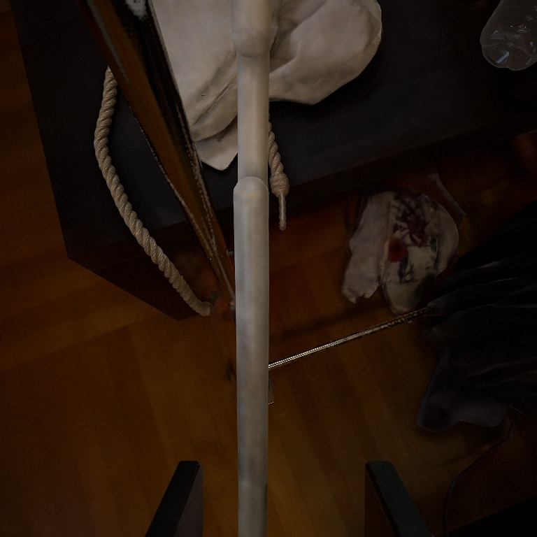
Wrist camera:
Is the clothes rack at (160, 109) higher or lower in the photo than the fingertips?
higher

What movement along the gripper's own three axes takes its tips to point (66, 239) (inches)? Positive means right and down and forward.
-7.3, -2.7, 9.7

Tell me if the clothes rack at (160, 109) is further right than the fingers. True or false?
false

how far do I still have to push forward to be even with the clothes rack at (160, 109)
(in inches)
3.2

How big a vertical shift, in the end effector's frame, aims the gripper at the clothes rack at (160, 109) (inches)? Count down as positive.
-5.0

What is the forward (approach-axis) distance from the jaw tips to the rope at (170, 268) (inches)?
9.5

